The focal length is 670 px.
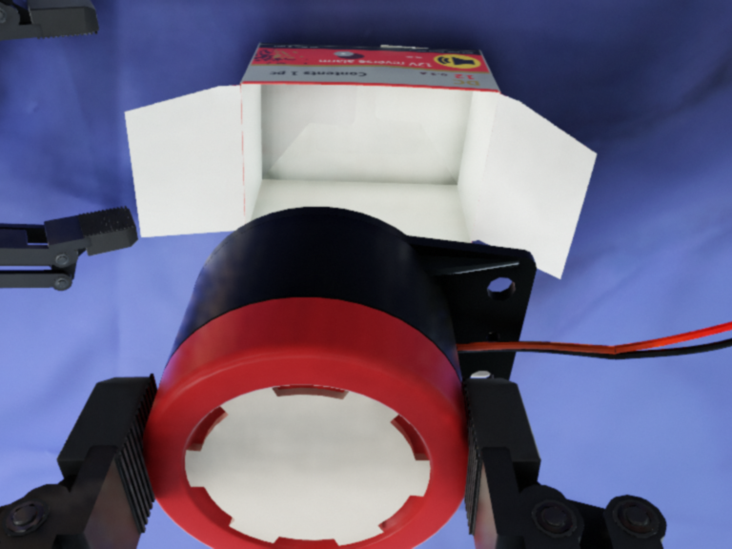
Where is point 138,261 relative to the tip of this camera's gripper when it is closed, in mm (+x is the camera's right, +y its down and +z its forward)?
(-92, -28, 186)

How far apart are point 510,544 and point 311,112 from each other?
0.661 feet

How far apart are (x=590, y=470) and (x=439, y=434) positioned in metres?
0.311

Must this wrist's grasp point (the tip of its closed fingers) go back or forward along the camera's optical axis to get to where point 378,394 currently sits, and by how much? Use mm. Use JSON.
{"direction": "back", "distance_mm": 18}

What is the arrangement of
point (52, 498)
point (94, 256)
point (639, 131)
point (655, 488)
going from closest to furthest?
point (52, 498), point (639, 131), point (94, 256), point (655, 488)

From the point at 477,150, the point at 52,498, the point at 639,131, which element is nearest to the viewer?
the point at 52,498

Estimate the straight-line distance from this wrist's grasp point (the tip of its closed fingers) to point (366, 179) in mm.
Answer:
172

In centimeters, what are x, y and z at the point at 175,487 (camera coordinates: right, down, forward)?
(-3.0, 3.4, 10.7)

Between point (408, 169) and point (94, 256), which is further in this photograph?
point (94, 256)

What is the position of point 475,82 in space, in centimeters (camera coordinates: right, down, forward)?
(3.5, -6.1, 21.3)

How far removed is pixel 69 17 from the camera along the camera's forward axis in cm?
20.6

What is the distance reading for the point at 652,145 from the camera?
0.266 meters

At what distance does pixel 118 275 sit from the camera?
30.4 cm

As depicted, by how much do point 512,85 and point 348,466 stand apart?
0.188 m

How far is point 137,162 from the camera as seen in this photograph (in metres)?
0.212

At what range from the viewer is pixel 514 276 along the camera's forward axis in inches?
5.14

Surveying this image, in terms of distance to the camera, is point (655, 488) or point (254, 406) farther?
point (655, 488)

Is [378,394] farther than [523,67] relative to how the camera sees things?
No

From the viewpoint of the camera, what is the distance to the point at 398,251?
0.121 m

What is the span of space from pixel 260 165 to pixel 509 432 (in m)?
0.192

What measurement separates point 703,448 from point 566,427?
0.078 m

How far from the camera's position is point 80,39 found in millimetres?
243

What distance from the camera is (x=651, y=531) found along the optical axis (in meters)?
0.083

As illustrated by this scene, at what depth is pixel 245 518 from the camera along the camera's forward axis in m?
0.113

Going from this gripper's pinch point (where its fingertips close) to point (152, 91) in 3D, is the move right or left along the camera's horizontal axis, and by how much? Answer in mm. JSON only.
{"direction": "left", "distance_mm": 71}

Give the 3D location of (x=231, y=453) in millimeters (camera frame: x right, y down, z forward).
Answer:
(-21, 28, 104)

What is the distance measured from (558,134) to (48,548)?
6.68 inches
